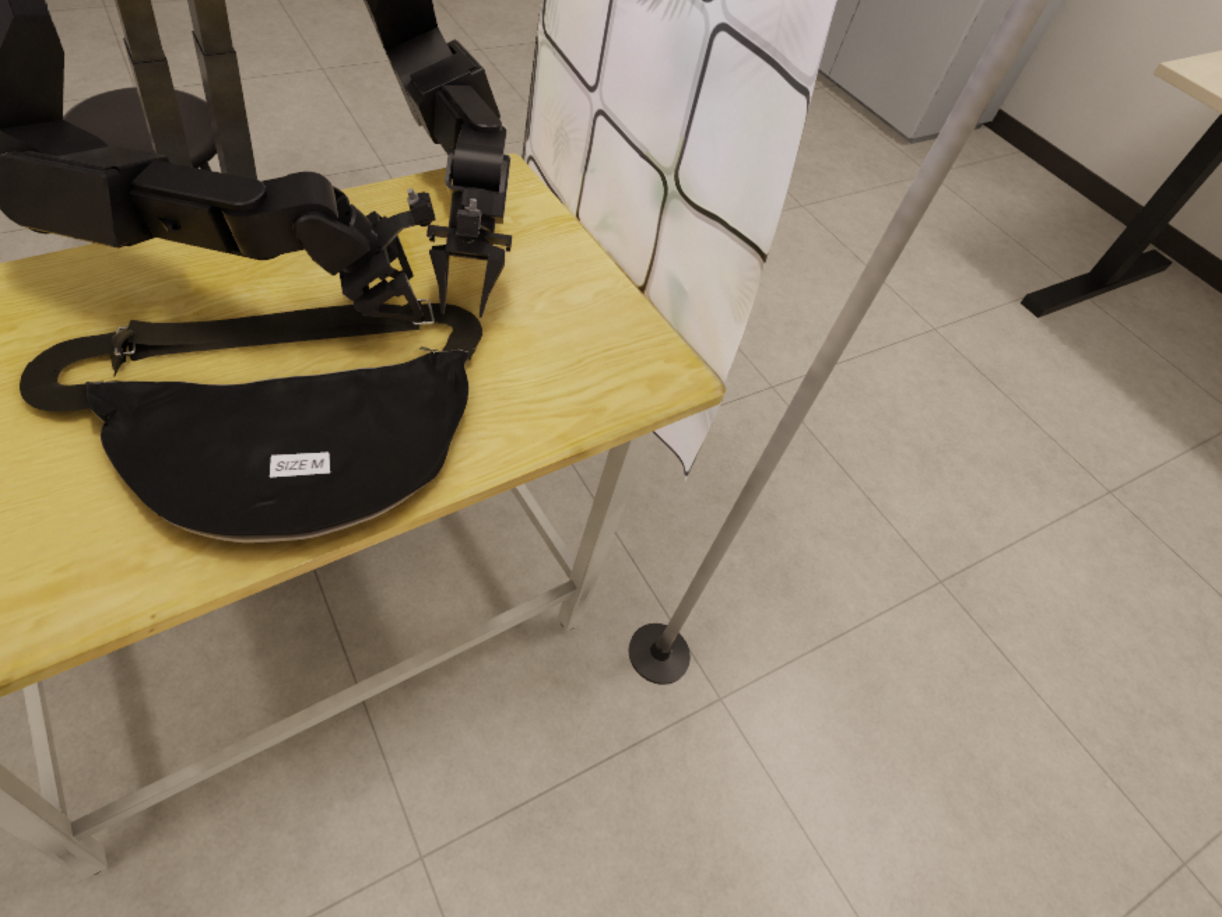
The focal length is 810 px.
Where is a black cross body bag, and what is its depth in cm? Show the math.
Pixel: (223, 480)
Opposite edges: (114, 468), (454, 433)
Apparent span = sqrt((454 - 114)^2 + (468 - 433)^2) = 342 px
True span: about 34.6 cm
Distance = focal length * true span / apparent span = 810 * 34.6 / 342 = 81.9 cm
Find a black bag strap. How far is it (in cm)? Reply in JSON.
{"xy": [136, 333], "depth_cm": 93.6}
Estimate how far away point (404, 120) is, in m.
2.660
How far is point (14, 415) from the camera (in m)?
0.864
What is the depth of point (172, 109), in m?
1.189
